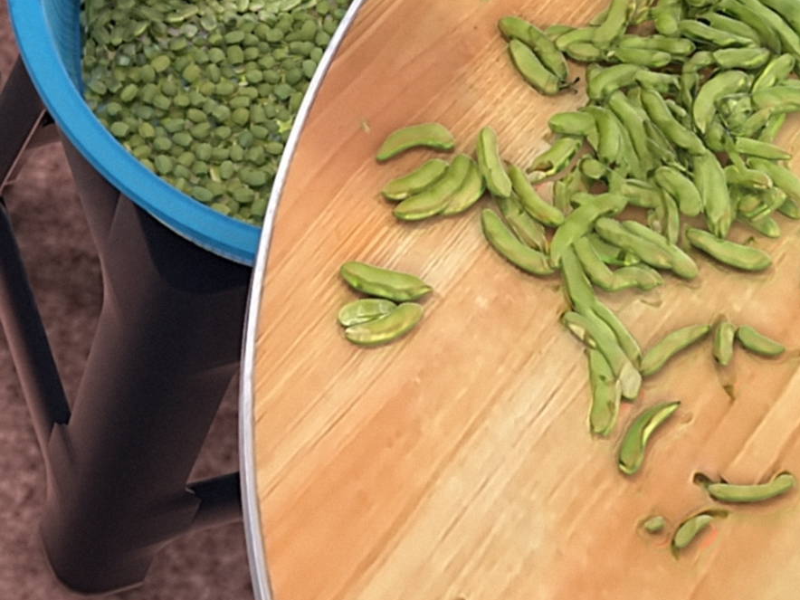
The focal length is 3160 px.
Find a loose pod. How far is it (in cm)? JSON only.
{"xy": [614, 357], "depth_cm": 179.2}
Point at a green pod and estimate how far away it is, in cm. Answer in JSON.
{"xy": [369, 325], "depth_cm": 176.7}
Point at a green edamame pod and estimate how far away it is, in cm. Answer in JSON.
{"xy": [604, 33], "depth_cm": 189.0}
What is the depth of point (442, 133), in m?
1.837
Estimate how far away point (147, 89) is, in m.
2.135
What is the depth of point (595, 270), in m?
1.810
